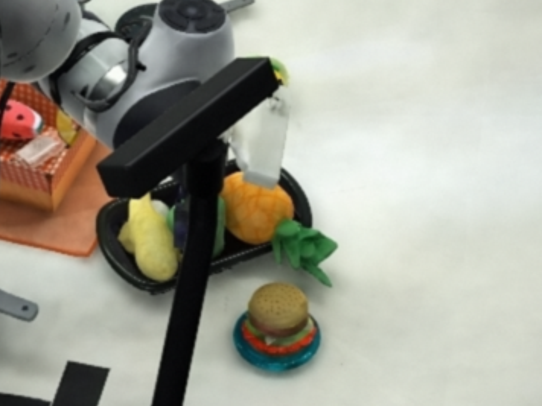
Operator: Estimate depth: the orange pineapple plush @ (268, 219). In metres, please. Just the number.
Robot: 1.84
Operator: Estimate depth: the spot at (445, 43). In metres, please. Just the number.
Robot: 2.16
Operator: At what distance from the camera does the spot at (347, 236) appear in metres? Just the number.
Robot: 1.92
Operator: Could you figure out which of the spot at (248, 15) and the spot at (462, 390) is farther away?
Robot: spot at (248, 15)
Operator: how about the spot at (475, 133), is it farther than 1 m from the camera
True or false?
Robot: true
Operator: Find the real distance, not the image one, between the spot at (347, 236) and the orange pineapple plush @ (268, 219). In metres, please. Just the number.
Robot: 0.13
